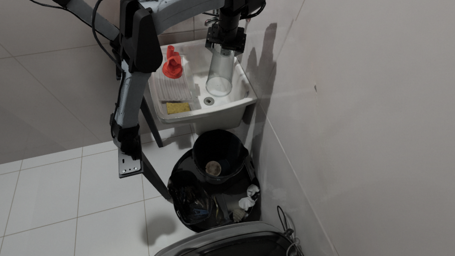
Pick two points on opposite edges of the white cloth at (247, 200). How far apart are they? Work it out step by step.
Real size ≈ 13.5 cm
Edges: (242, 209), (257, 186)
Apparent size = √((257 - 242)² + (209 - 186)²) = 27 px
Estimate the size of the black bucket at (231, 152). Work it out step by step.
Real size ≈ 26.4 cm
Edges: (197, 170), (239, 138)
Apparent size = √((239 - 197)² + (170 - 138)²) = 53 px
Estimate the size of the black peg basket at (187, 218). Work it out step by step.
Real size ≈ 28.9 cm
Edges: (172, 173), (203, 220)
Apparent size = √((203 - 172)² + (220 - 173)²) = 56 px
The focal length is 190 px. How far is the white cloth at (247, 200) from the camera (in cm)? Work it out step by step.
Depth = focal length × real size / apparent size = 190 × 13.5 / 27 = 95.0 cm
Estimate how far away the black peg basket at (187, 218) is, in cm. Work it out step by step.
Depth = focal length × real size / apparent size = 190 × 28.9 / 56 = 98.1 cm
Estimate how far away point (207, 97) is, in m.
1.139
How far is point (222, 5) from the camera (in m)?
0.429
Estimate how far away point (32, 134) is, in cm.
140.6
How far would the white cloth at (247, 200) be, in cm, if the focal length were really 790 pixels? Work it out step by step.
Depth = focal length × real size / apparent size = 790 × 13.5 / 27 = 395.0 cm
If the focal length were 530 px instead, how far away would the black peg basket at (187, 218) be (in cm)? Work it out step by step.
Depth = focal length × real size / apparent size = 530 × 28.9 / 56 = 273.5 cm
